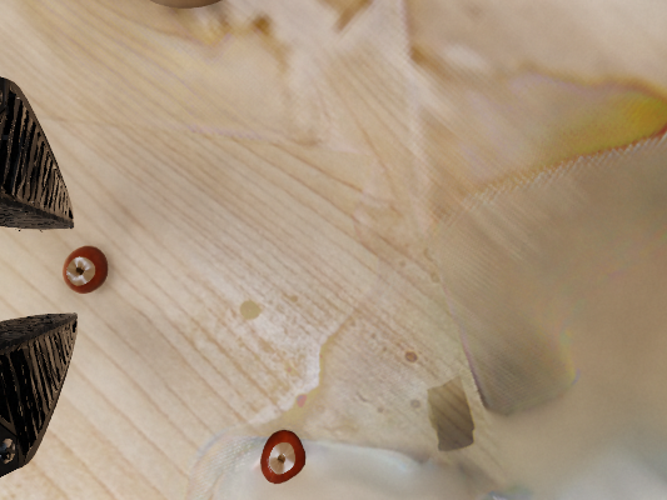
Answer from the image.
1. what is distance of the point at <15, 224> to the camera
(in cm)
I'd say 17.9 centimetres.
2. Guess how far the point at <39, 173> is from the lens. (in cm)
The point at <39, 173> sits about 16.4 centimetres away.
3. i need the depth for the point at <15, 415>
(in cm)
It's about 14.8 centimetres away.
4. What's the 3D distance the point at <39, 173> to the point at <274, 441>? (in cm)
approx 10.0 centimetres
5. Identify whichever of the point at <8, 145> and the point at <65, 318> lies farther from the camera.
Farther: the point at <65, 318>
